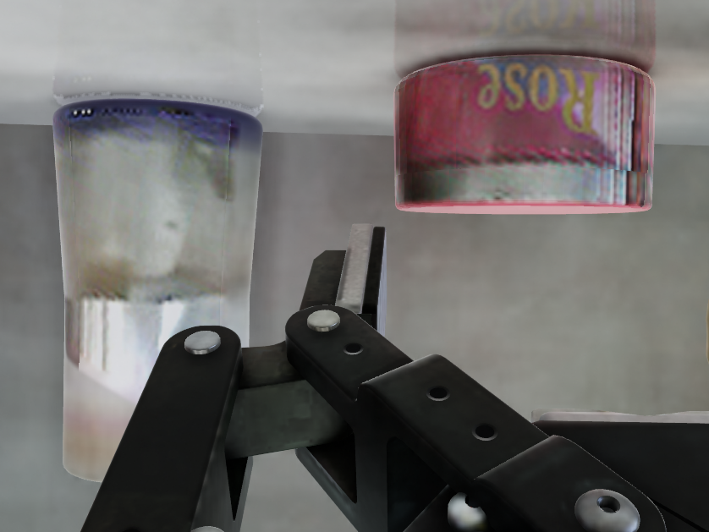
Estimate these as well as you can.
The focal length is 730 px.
### The pink tin @ (489,95) is less than 25 centimeters from camera, true? Yes or no?
yes

### Tell me by how much the point at (583,255) is farther from the camera than the point at (420,389). Tell me briefly.
Just about 21.1 centimeters.

### If you measured straight from the point at (266,434) to the pink tin @ (489,95) with a ruler, what would you get? Tell me briefly.
My estimate is 8.5 centimeters.

### Does the point at (266,434) appear closer to the camera than the point at (261,516) in this picture? Yes or no?
yes

### In three-dimensional space, how far apart are the point at (535,370) and the point at (583,255)? Tell me briefly.
Estimated: 5.3 centimeters.

### For the point at (535,370) and the point at (128,372), whose distance to the camera is larger? Tell me briefly.
the point at (535,370)

### the depth at the point at (443,507)? Tell me briefly.
The depth is 8.7 centimeters.

